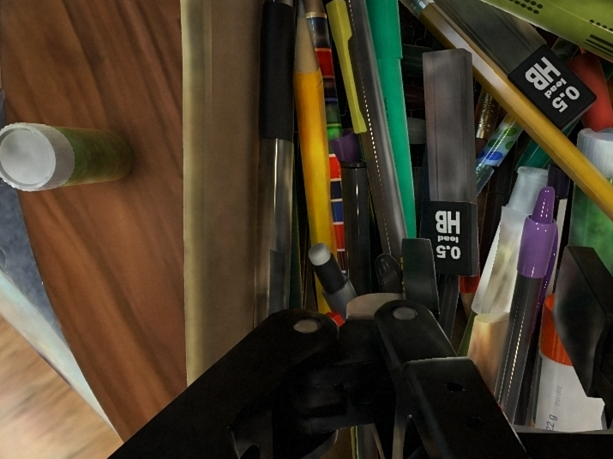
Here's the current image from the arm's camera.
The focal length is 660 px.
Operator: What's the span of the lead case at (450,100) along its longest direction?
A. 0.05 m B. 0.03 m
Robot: A
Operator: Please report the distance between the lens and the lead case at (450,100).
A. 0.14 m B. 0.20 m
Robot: B
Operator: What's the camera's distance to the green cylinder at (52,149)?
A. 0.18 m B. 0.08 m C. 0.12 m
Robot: A
